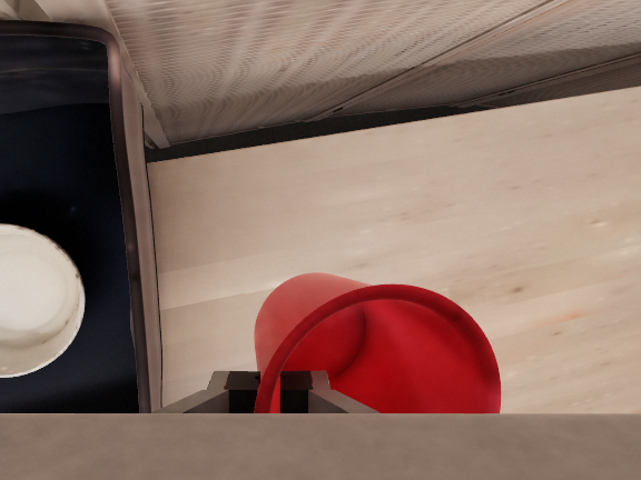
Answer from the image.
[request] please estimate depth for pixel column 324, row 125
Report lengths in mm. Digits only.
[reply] 1248
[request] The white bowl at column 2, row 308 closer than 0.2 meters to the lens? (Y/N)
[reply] N
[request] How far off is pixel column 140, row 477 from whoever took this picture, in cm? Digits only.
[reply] 8.4
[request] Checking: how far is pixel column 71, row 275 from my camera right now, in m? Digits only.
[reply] 0.388
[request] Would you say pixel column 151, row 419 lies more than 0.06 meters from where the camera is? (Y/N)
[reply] Y
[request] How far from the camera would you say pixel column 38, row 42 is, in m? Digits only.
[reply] 0.225
